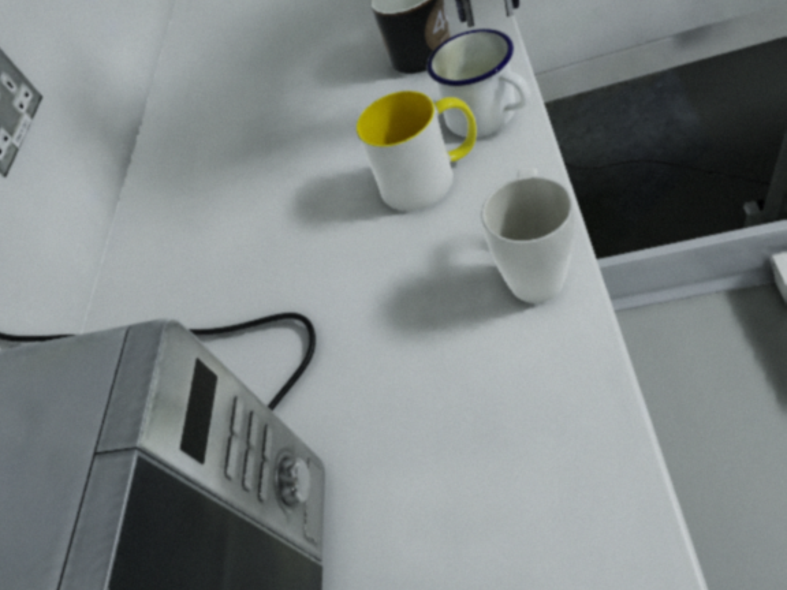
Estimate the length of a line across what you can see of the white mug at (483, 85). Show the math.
True span ≈ 11.3 cm
Endpoints: (459, 34), (502, 126)
Span in the image = √((502 - 459)² + (126 - 34)²) = 102 px
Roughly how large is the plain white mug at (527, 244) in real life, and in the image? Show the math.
True span ≈ 11.6 cm
Endpoints: (527, 167), (527, 301)
Span in the image = 301 - 167 = 134 px
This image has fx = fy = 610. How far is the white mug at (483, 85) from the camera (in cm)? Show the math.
Depth = focal length · true span / span in the image = 610 · 11.3 / 102 = 67.6 cm
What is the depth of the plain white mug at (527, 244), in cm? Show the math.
Depth = focal length · true span / span in the image = 610 · 11.6 / 134 = 52.8 cm
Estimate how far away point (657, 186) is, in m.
1.660
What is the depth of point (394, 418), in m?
0.532
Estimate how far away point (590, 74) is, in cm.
189.7
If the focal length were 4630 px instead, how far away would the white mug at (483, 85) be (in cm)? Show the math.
Depth = focal length · true span / span in the image = 4630 · 11.3 / 102 = 512.9 cm
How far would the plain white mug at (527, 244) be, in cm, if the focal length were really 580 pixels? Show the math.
Depth = focal length · true span / span in the image = 580 · 11.6 / 134 = 50.2 cm
